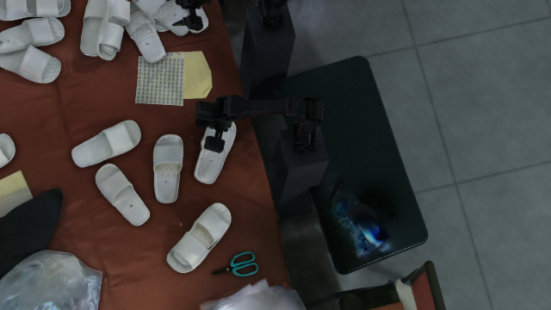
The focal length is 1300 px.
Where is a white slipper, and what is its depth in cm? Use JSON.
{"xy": [165, 182], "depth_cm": 434.8}
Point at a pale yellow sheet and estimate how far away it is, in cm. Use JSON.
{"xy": [197, 75], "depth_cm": 446.5}
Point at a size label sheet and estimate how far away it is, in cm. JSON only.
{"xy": [155, 77], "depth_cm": 445.3}
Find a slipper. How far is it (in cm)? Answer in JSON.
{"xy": [140, 34], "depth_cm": 447.8}
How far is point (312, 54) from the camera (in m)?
5.329
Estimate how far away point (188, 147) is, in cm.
439.6
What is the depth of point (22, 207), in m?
4.255
